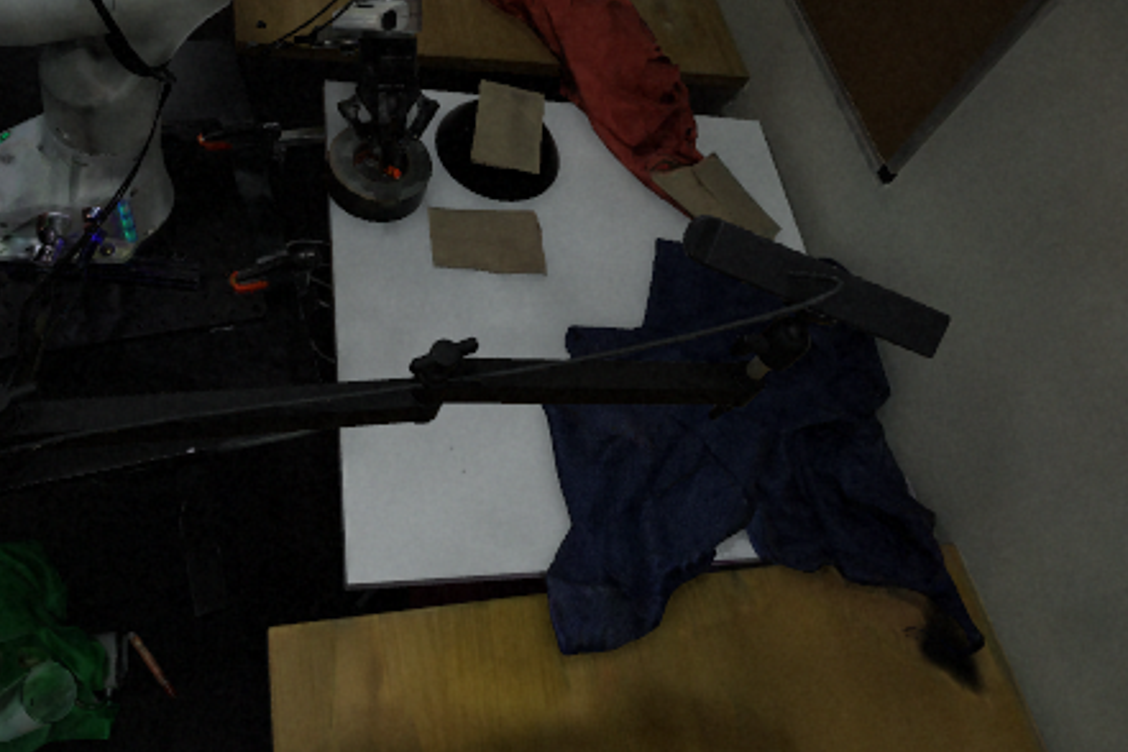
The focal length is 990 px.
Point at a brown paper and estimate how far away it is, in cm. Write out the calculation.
Position in the image: (502, 244)
Endpoints: (430, 239), (541, 243)
Size in the image = √((541 - 430)² + (243 - 239)²) = 111 px
Physical size ≈ 16.6 cm
Depth = focal length × physical size / size in the image = 990 × 16.6 / 111 = 148.1 cm
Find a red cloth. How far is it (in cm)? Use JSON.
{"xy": [661, 113], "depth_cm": 167.1}
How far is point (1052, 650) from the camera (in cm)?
120.4
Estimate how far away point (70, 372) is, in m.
1.057
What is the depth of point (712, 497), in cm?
123.5
